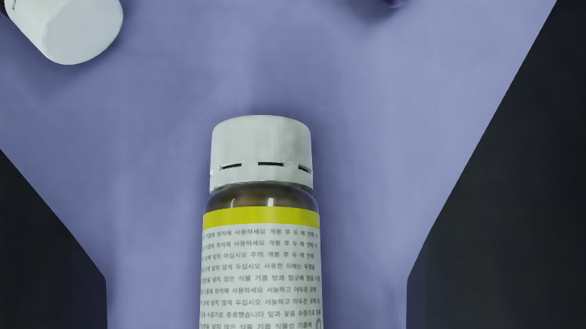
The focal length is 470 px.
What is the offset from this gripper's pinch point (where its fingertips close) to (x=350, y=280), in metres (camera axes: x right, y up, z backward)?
(0.020, 0.002, -0.010)

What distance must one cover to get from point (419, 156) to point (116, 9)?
8.0 centimetres

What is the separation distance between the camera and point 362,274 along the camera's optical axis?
106mm

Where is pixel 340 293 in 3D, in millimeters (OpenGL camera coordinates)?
(11, -29, -105)

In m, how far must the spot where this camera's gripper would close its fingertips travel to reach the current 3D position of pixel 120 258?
0.034

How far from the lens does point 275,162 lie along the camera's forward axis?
91 millimetres

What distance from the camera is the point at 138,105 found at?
0.117m

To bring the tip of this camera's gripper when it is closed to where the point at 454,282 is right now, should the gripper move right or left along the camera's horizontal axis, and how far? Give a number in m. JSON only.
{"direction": "right", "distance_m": 0.031}

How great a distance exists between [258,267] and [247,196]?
0.013 meters

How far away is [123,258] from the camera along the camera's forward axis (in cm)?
10.6

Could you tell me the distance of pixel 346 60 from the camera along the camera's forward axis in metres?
0.121

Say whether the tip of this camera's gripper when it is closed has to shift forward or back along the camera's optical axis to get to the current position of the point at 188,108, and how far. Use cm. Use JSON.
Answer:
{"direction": "forward", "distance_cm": 2.1}

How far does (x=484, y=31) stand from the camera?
0.403 ft

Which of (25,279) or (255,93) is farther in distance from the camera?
(255,93)

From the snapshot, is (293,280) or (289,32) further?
(289,32)

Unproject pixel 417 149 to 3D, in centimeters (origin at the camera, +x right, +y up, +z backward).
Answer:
(3.0, 0.4, -11.4)

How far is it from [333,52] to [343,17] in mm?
10

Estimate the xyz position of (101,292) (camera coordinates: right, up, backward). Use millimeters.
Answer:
(-38, -25, -93)

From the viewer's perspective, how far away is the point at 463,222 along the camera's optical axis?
6.6 cm

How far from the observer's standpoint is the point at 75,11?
0.338 ft

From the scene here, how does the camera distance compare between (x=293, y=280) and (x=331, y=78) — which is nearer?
(x=293, y=280)

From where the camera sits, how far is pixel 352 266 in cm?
10.6

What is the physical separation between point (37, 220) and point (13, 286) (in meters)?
0.010

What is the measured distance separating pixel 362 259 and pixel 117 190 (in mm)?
59

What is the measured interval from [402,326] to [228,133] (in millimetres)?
56
